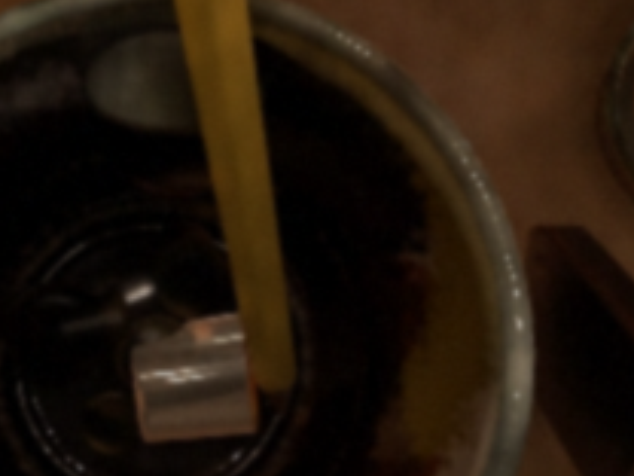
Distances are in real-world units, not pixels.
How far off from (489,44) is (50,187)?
0.299 feet

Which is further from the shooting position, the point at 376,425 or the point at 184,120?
the point at 376,425

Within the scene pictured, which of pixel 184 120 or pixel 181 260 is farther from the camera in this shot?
pixel 181 260

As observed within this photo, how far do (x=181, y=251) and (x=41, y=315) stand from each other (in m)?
0.025

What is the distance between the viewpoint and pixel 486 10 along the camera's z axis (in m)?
0.200

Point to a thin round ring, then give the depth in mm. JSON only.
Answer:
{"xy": [623, 154], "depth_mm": 194}

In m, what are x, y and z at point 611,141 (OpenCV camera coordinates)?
(0.054, -0.018, 0.200)

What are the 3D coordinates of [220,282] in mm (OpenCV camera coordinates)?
(-16, 7, 166)

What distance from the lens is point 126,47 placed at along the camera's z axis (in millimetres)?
113

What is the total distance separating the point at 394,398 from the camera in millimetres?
140

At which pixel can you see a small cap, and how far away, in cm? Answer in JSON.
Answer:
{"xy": [190, 379], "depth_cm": 16.1}

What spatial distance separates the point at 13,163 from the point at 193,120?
0.034 m

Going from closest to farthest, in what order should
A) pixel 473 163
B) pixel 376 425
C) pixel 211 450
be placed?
pixel 473 163 < pixel 376 425 < pixel 211 450

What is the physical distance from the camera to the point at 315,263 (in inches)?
6.43

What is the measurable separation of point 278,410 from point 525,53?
0.084 metres

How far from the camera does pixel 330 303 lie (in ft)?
0.535

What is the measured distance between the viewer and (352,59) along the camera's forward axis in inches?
4.20

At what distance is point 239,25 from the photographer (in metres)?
0.098

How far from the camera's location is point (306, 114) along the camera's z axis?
0.414ft
